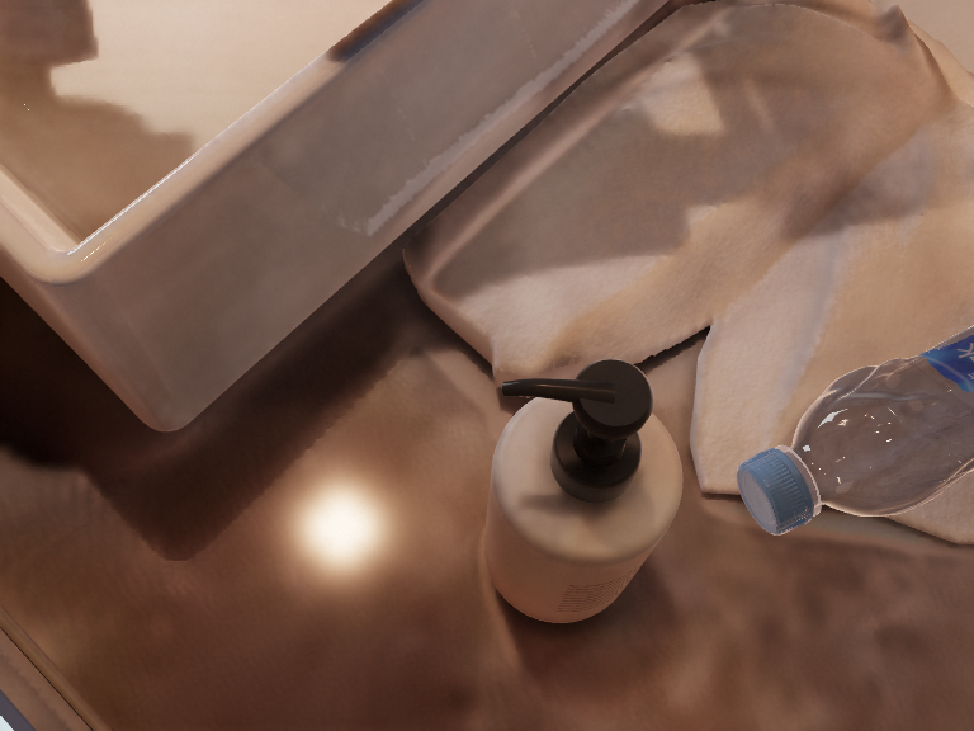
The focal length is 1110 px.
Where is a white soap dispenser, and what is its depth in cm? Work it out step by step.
Location: (572, 565)
Edges: (488, 501), (668, 527)
Apparent span = sqrt((668 - 488)**2 + (527 - 501)**2) = 182 px
True span ~ 6.0 cm
Distance = focal length * true span / apparent span = 1110 * 6.0 / 182 = 36.6 cm
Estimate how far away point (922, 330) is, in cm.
50.5
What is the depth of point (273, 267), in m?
0.431
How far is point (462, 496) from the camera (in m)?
0.474
